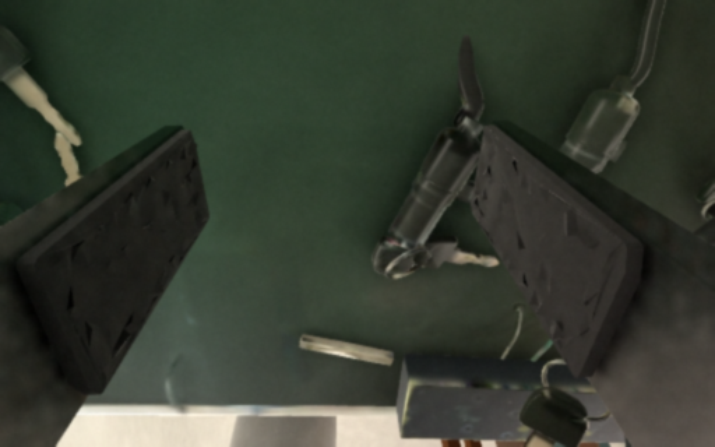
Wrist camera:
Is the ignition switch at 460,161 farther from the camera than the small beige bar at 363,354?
No.
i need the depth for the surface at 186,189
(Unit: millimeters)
83 millimetres.
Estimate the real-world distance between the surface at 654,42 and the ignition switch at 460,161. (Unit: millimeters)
86 millimetres.
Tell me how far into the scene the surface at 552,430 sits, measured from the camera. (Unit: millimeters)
151 millimetres.
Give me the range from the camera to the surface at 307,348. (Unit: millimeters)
232 millimetres.
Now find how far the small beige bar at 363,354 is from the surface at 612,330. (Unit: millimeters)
199 millimetres.
